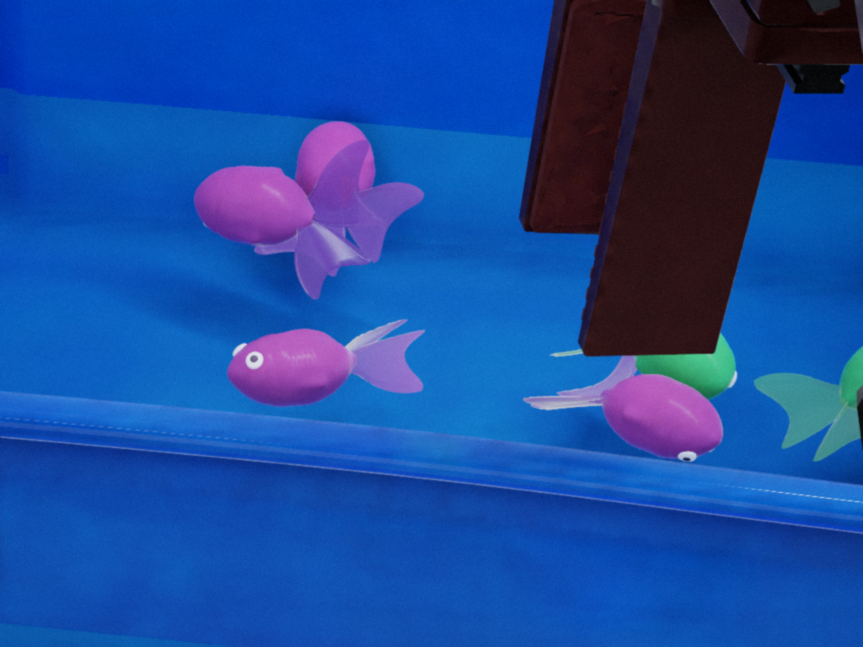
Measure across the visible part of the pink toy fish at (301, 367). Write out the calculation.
Physical size ≈ 3.5 cm
Edges: (226, 374), (404, 358)
Size in the image = sqrt((404 - 226)^2 + (374 - 358)^2) = 179 px
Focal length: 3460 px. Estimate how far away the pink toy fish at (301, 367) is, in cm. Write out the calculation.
Distance from the camera = focal length * physical size / size in the image = 3460 * 3.5 / 179 = 67.7 cm
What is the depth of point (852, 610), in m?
0.588
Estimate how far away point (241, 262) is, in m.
0.763
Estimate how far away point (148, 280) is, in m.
0.758
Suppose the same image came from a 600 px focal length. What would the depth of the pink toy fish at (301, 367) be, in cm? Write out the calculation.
Distance from the camera = focal length * physical size / size in the image = 600 * 3.5 / 179 = 11.7 cm
